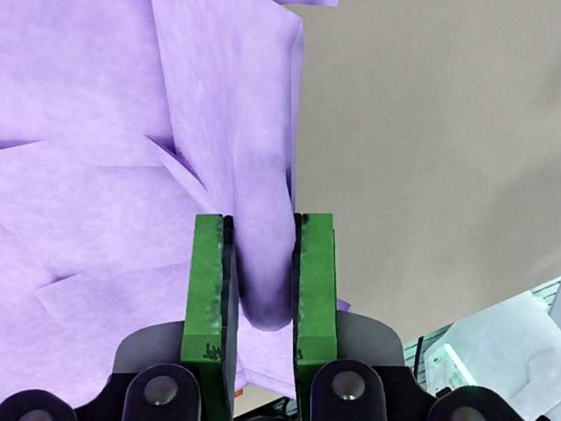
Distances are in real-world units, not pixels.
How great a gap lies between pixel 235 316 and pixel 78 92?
10.5 cm

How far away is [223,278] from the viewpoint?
12.2 centimetres

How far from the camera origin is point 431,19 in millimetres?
292

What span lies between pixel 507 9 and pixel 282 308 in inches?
9.50

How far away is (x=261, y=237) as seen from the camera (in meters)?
0.124

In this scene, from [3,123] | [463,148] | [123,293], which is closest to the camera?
[3,123]

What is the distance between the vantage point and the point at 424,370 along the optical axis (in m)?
0.845

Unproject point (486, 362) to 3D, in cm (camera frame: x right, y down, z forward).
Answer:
(24.0, 17.7, 73.1)

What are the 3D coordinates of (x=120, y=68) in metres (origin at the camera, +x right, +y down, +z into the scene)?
(-0.049, -0.043, 0.194)

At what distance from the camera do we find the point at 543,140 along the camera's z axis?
1.288 ft

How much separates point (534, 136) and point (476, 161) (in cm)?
4.2

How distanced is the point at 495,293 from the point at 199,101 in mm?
392

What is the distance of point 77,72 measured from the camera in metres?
0.196

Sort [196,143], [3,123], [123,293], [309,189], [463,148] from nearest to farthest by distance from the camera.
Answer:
[196,143] < [3,123] < [123,293] < [309,189] < [463,148]

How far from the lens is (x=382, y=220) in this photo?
1.228 feet

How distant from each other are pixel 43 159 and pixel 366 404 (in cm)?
15.8

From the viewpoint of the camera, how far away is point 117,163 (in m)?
0.220

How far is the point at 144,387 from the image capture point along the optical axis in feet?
0.334

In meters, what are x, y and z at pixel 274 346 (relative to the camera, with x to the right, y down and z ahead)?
(-0.003, 0.073, 0.337)

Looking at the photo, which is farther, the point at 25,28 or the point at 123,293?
the point at 123,293

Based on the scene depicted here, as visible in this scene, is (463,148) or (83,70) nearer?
(83,70)

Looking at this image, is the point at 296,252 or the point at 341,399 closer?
the point at 341,399

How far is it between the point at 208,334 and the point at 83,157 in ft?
0.413
